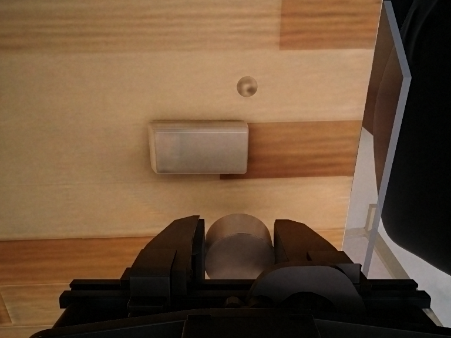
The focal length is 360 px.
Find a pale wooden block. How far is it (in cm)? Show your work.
Position in the image: (202, 149)
Edges: (149, 147), (247, 147)
Size in the image = 247 - 149 = 98 px
Real size: about 4.2 cm
Depth = focal length * real size / size in the image = 360 * 4.2 / 98 = 15.4 cm
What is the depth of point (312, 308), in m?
0.094
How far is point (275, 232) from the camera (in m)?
0.131
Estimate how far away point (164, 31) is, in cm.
14.2
